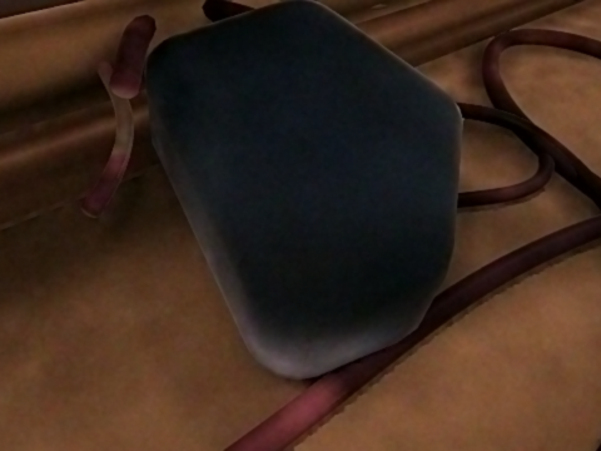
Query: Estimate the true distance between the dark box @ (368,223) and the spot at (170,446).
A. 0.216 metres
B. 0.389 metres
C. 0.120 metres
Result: C. 0.120 metres
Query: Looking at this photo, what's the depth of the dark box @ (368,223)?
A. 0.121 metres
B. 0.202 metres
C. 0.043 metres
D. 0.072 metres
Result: B. 0.202 metres
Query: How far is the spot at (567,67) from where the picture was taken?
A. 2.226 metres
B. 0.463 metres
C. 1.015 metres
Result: B. 0.463 metres
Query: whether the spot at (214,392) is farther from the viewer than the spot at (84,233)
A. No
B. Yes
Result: A. No
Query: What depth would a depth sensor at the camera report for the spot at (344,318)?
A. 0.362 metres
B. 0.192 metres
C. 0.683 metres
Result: B. 0.192 metres
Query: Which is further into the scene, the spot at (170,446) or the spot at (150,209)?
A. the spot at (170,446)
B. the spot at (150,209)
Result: B. the spot at (150,209)
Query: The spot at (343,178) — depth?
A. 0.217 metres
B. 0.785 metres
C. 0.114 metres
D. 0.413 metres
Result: A. 0.217 metres
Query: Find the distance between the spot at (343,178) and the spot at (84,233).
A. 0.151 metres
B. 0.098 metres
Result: A. 0.151 metres
